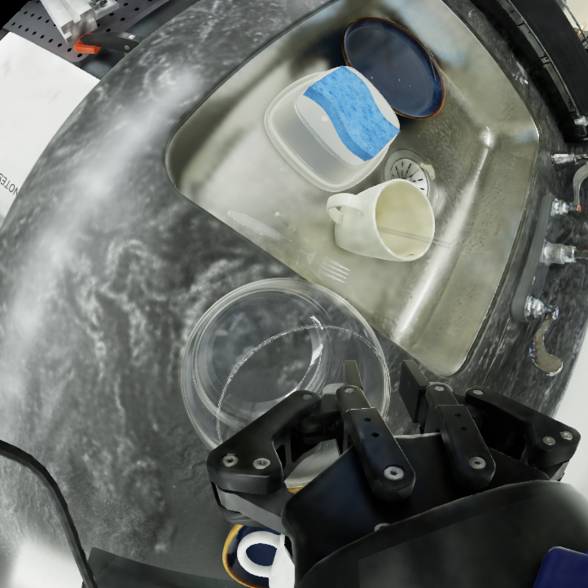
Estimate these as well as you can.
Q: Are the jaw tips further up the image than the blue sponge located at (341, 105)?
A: No.
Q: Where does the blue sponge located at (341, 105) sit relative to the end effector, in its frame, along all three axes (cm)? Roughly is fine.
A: About 1 centimetre left, 25 centimetres up and 16 centimetres forward.
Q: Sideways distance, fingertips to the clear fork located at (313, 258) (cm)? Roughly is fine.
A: About 5 centimetres left.
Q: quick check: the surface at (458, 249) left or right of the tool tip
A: Should be right.
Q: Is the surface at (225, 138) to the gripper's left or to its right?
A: That's left.
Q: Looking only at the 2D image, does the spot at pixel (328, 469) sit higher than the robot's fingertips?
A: No.
